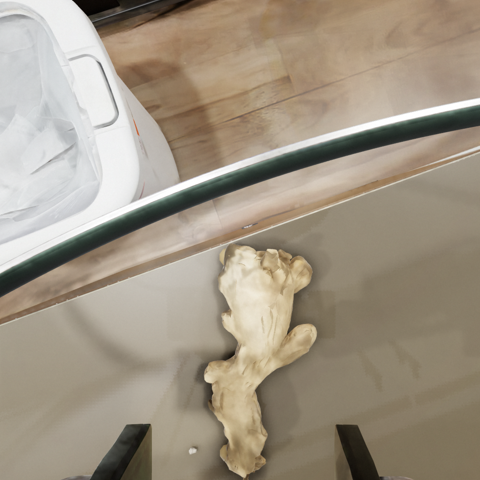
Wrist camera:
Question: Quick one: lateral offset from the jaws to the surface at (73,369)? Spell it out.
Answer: Left eight centimetres

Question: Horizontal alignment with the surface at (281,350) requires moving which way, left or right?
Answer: Right

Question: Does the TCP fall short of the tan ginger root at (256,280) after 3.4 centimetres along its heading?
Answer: Yep

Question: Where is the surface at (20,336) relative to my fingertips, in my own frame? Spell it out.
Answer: Left eleven centimetres, up two centimetres, forward seven centimetres

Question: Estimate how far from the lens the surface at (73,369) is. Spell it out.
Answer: Twenty-two centimetres

